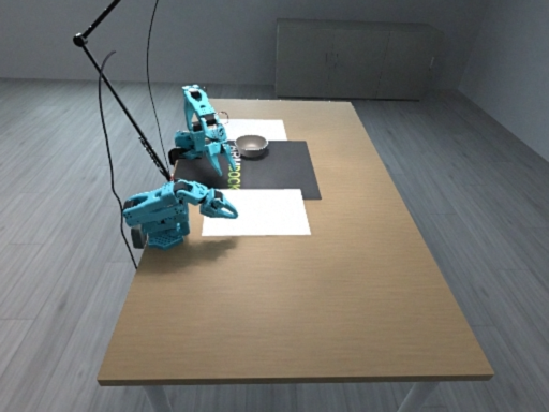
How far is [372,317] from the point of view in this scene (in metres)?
0.750

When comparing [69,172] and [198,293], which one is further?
[69,172]

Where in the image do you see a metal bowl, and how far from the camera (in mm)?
[251, 147], 1313 mm

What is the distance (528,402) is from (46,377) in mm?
1870

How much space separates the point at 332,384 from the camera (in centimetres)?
135.8

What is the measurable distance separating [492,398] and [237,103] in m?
1.642

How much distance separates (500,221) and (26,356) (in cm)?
262.5

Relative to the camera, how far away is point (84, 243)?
1912 millimetres

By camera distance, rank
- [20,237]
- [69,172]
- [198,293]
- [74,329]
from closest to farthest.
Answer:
1. [198,293]
2. [74,329]
3. [20,237]
4. [69,172]

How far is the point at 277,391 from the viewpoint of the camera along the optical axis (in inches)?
52.39

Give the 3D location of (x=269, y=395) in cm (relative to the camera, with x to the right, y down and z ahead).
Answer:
(-1.8, 72.4, 131.7)

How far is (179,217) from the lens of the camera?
0.842 metres

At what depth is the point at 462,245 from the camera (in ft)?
6.594

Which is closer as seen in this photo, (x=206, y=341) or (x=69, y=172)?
(x=206, y=341)

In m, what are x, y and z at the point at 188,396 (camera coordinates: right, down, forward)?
(-0.327, 0.721, 1.303)

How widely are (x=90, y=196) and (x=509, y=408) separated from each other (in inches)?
95.86

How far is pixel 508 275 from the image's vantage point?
6.039 ft

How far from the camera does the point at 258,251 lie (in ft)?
2.927
